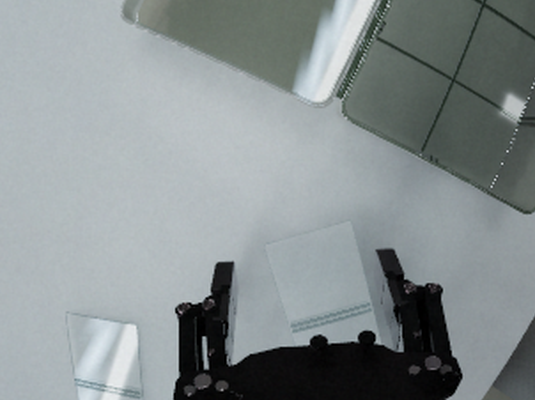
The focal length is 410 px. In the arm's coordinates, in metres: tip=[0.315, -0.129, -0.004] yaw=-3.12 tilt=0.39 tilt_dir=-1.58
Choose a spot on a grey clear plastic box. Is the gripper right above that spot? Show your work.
Grey clear plastic box: pixel (511, 7)
Going straight down, the gripper lands at: (300, 241)
Gap right in the image ≈ 0.144 m
Gap up in the image ≈ 0.131 m
Image right, in the arm's axes = (cos(yaw), sin(yaw)) = (cos(-3.12), sin(-3.12)) = (-1.000, -0.022)
Image up, in the arm's axes = (-sin(yaw), cos(yaw)) = (0.022, -1.000)
Move = gap right × image right + gap up × image up = 0.144 × (-1.000, -0.022) + 0.131 × (0.022, -1.000) = (-0.141, -0.134) m
Goal = tip + move = (0.315, -0.129) + (-0.141, -0.134) = (0.174, -0.263) m
Distance to move = √((-0.141)² + (-0.134)²) = 0.195 m
Lined up (within 0.02 m)? 0.195 ≥ 0.02, so no
